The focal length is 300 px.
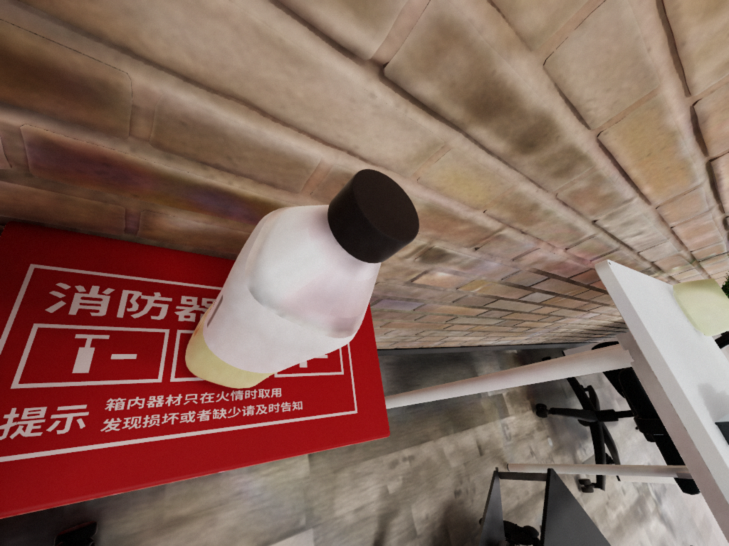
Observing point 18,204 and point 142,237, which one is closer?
point 18,204

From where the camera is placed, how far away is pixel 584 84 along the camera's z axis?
21.5 centimetres

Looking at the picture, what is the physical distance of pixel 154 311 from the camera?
10.47 inches

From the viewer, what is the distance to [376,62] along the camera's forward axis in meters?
0.181

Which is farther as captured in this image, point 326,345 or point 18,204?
point 18,204

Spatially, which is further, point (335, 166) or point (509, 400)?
point (509, 400)

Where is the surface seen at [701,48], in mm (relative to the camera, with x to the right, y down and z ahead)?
(233, -155, 206)

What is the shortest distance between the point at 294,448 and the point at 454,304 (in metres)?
0.480

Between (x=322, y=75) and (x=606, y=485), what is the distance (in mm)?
2345

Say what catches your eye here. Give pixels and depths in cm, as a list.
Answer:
- artificial plant (707, 308): 65.3 cm
- tall drink bottle (308, 302): 14.0 cm

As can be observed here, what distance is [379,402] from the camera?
36.5cm

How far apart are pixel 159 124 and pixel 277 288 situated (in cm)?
14.3

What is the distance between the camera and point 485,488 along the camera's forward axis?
3.616 ft

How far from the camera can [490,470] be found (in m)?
1.154

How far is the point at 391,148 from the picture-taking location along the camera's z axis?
23.6 centimetres

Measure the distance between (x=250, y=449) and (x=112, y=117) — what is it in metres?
0.267

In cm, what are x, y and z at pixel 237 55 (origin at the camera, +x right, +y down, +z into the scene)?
(-6.8, -11.7, 16.1)

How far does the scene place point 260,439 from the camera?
27.2cm
